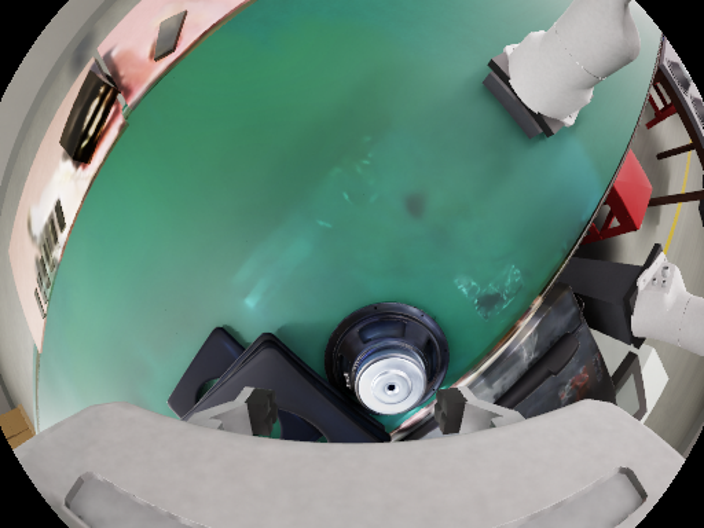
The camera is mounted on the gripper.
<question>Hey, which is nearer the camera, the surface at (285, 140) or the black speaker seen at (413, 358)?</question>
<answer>the black speaker seen at (413, 358)</answer>
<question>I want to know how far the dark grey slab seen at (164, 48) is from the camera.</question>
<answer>around 39.1 cm</answer>
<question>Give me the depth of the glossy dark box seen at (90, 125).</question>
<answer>around 37.7 cm</answer>
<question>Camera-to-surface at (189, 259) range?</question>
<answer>around 43.2 cm</answer>
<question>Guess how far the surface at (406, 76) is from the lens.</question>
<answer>around 39.4 cm</answer>
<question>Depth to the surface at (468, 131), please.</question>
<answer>around 39.4 cm</answer>
